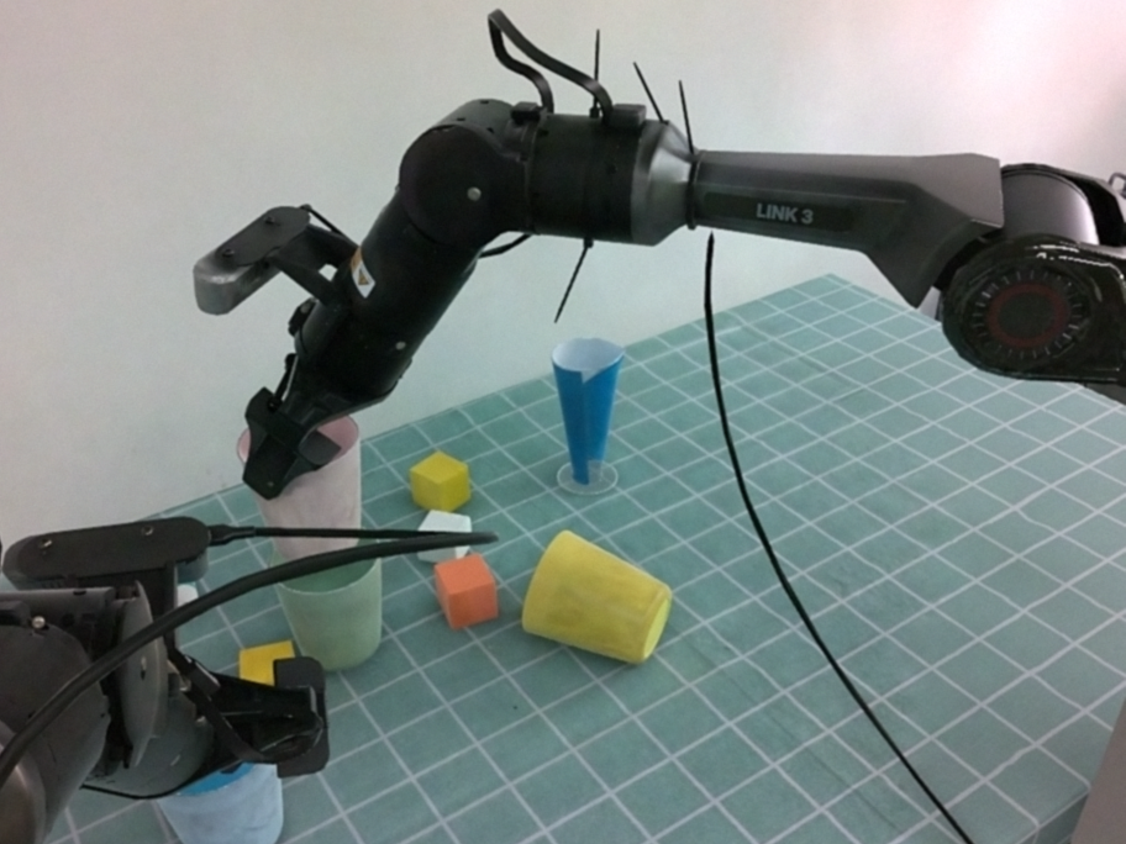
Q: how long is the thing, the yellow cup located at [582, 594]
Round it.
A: 10 cm
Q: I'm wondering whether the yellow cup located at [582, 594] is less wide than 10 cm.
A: Yes
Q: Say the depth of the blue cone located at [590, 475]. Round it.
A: 89 cm
